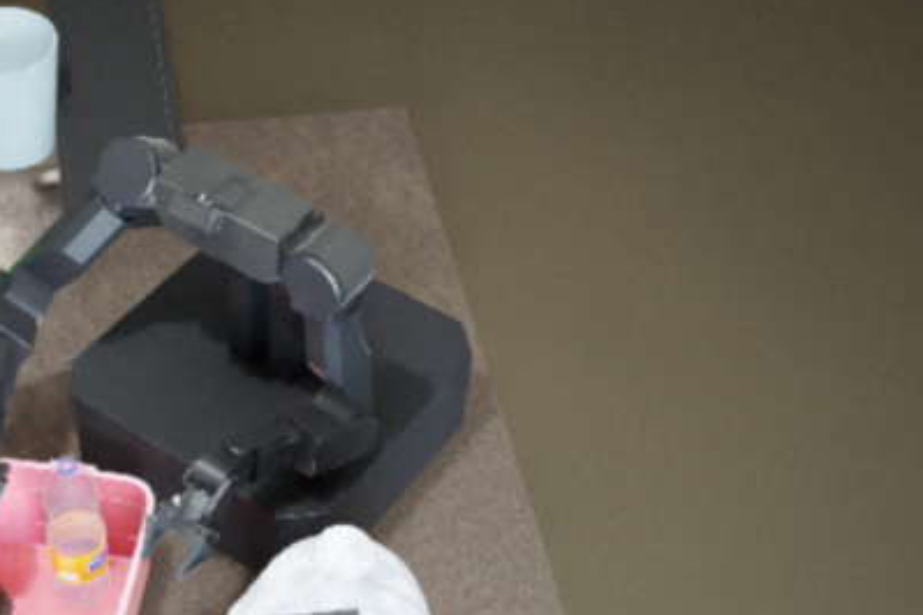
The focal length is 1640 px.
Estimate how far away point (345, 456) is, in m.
2.89
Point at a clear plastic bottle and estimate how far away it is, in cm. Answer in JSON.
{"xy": [72, 551], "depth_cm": 289.9}
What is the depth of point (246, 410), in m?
3.07
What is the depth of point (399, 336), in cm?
320.3
